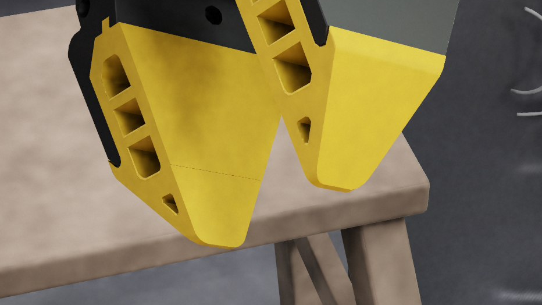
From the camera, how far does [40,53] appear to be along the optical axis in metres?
1.163

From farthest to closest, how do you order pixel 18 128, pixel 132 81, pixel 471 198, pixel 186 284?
1. pixel 186 284
2. pixel 471 198
3. pixel 18 128
4. pixel 132 81

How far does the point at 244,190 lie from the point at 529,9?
93.7 cm

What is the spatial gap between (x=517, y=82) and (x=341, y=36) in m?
1.036

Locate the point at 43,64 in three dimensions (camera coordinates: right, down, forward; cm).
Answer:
(-16.6, -6.4, 115.3)

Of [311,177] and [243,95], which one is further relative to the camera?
[243,95]

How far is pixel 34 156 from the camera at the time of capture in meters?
1.075

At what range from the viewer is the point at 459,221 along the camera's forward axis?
1.423 metres

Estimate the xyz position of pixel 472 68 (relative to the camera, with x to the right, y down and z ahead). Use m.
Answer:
(0.173, -0.071, 1.354)

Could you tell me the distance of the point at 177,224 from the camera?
0.411 m

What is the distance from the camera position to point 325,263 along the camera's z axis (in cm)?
130.5

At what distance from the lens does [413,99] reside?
374 mm

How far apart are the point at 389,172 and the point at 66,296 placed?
0.610 meters

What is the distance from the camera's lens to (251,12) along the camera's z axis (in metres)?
0.374

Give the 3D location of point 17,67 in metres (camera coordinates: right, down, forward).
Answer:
(-0.185, -0.062, 1.150)

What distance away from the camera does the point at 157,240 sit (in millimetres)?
1019

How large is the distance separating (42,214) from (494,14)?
0.481m

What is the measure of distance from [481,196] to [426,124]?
98 millimetres

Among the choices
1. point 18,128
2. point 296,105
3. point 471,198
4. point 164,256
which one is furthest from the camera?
point 471,198

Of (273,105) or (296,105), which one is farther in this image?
(273,105)

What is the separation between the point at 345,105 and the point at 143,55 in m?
0.072

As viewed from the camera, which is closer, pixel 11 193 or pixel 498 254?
pixel 11 193

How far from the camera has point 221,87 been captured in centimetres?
42.6
